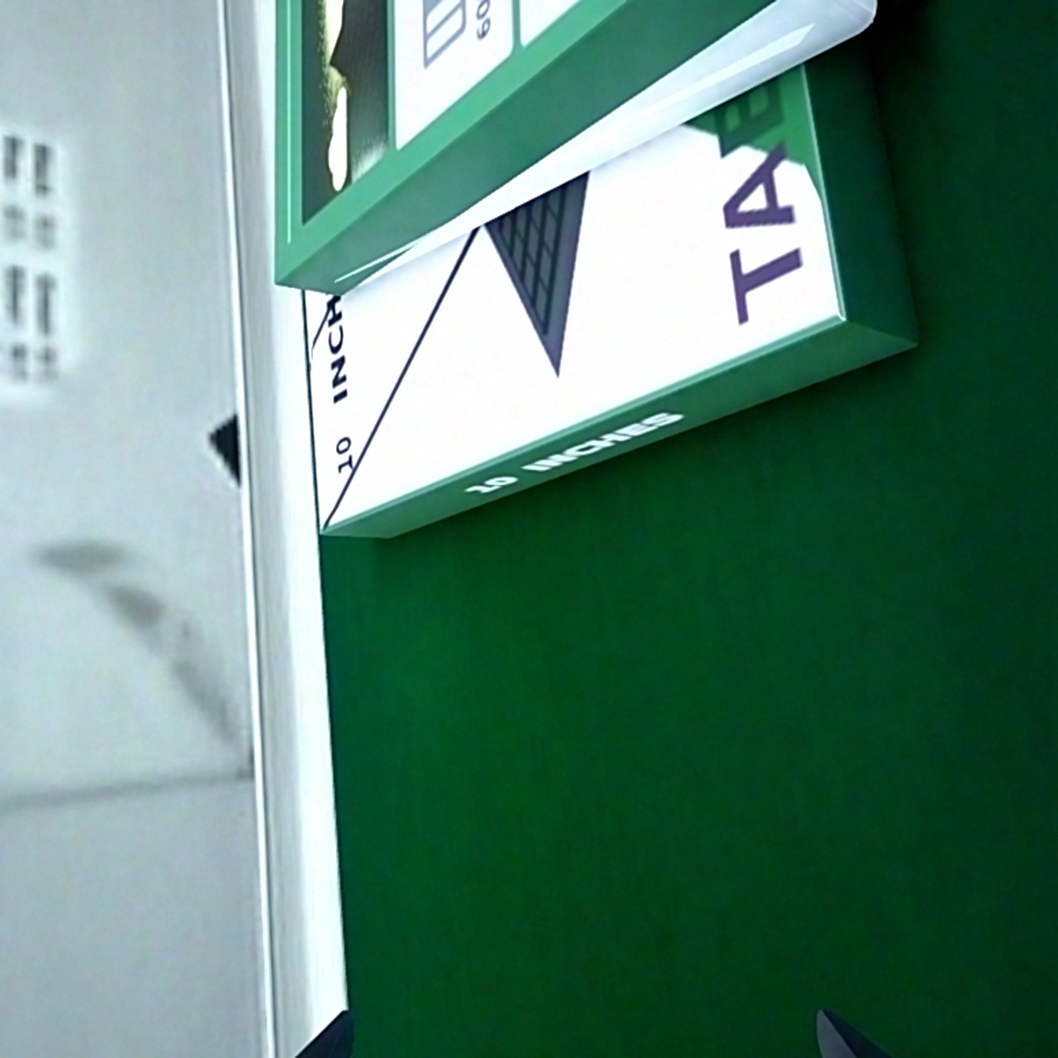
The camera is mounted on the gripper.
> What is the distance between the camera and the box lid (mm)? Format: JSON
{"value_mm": 304}
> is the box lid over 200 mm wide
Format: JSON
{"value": false}
